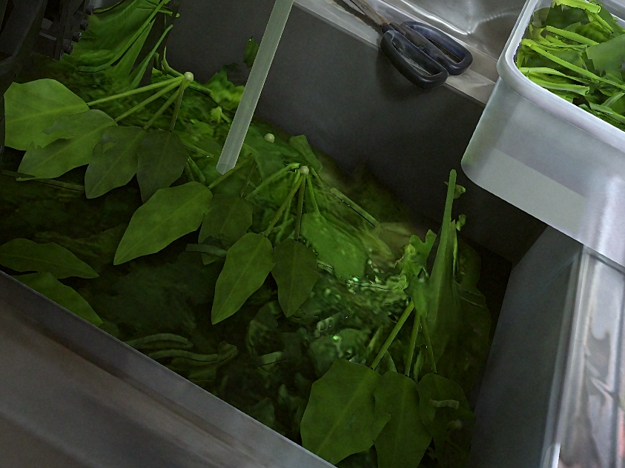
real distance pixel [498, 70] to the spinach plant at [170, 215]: 275 mm
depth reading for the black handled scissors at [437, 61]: 674 mm
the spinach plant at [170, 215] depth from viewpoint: 594 mm
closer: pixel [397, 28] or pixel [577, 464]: pixel [577, 464]
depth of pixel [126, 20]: 702 mm
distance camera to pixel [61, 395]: 313 mm
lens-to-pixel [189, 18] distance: 718 mm
